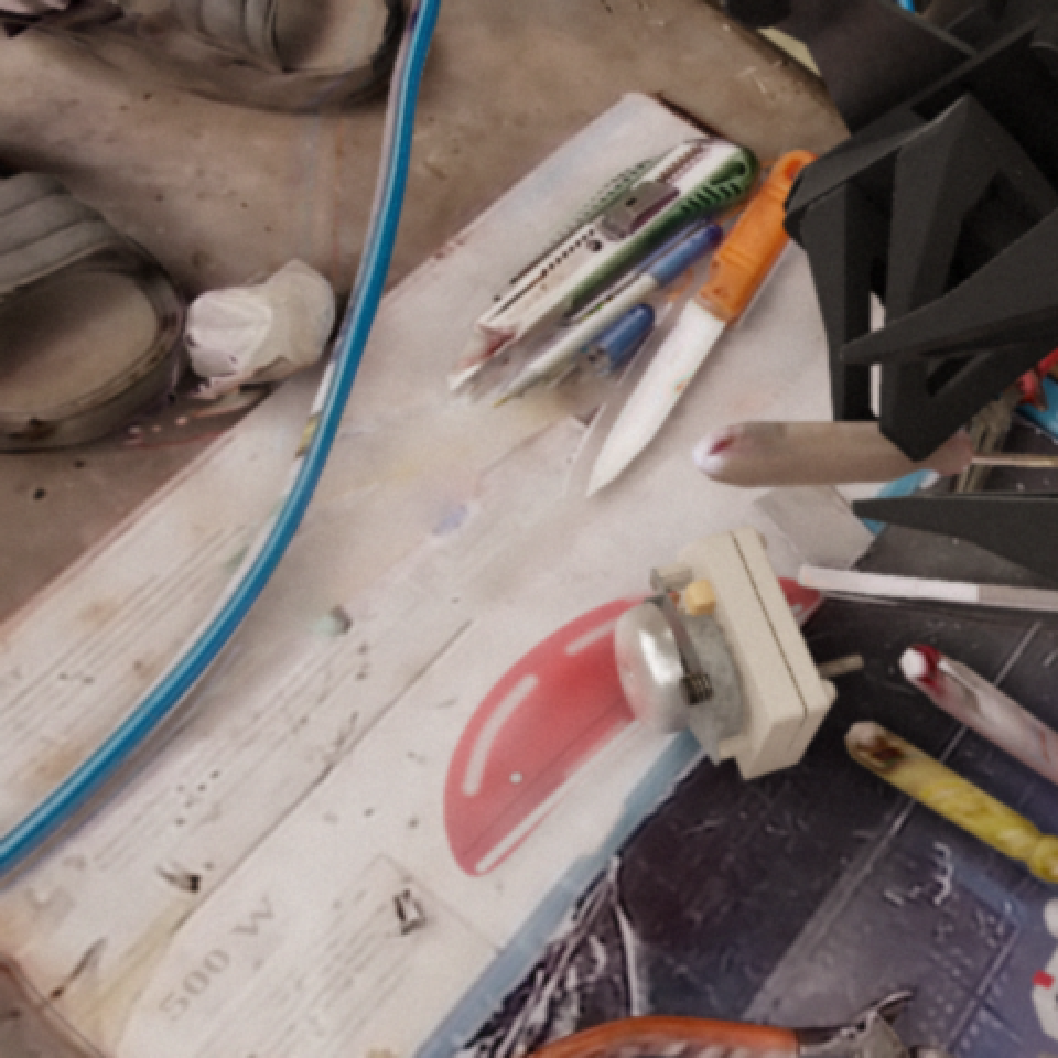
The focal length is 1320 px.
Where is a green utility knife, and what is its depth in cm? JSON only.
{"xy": [638, 210], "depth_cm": 52.3}
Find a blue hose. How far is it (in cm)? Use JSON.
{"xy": [54, 821], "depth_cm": 39.2}
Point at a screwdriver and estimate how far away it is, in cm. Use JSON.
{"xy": [810, 448], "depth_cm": 30.3}
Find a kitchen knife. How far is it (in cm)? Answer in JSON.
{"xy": [735, 281], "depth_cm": 52.5}
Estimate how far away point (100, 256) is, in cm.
48.5
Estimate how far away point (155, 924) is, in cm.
39.2
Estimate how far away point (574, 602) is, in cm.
46.1
